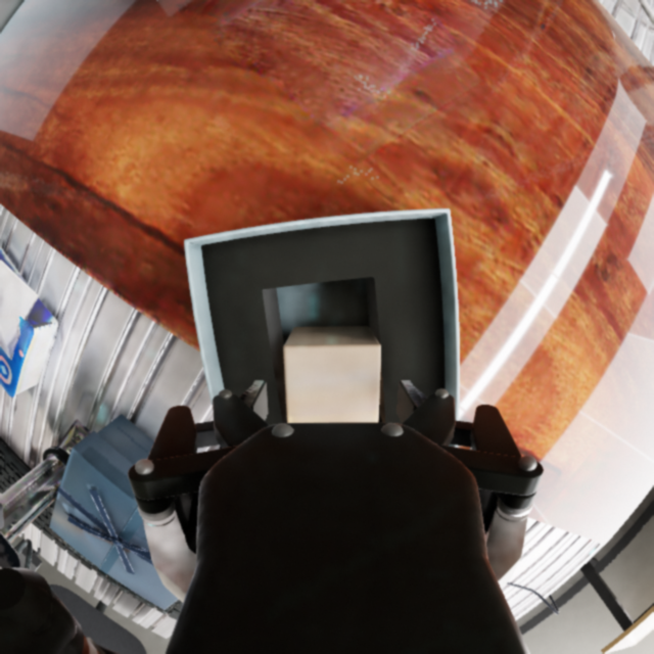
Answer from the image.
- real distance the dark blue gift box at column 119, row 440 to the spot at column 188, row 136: 10.3 inches
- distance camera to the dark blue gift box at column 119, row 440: 9.3 inches
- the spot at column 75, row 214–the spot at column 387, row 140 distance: 11.0 inches
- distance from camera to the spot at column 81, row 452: 7.6 inches
